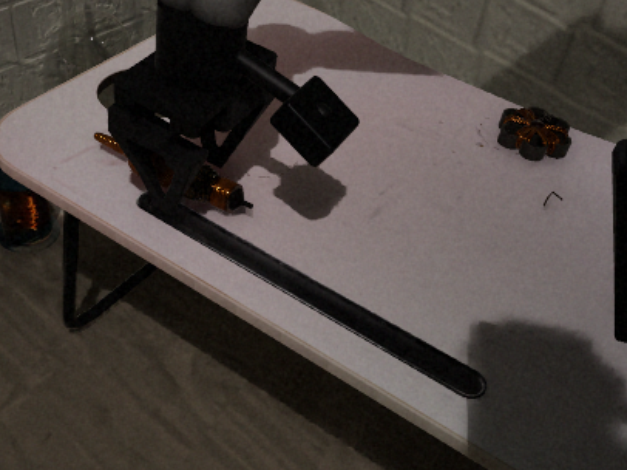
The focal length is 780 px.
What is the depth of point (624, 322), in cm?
29.1
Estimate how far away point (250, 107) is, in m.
0.526
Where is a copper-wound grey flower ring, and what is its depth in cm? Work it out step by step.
Pixel: (539, 130)
Opposite edges: (499, 133), (567, 133)
Span in pixels = 567 - 499 = 68 px
Real span ≈ 5.9 cm
Distance from the camera = focal length · real span / span in pixels = 780 · 5.9 / 68 = 67.7 cm
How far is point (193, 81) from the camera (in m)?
0.481
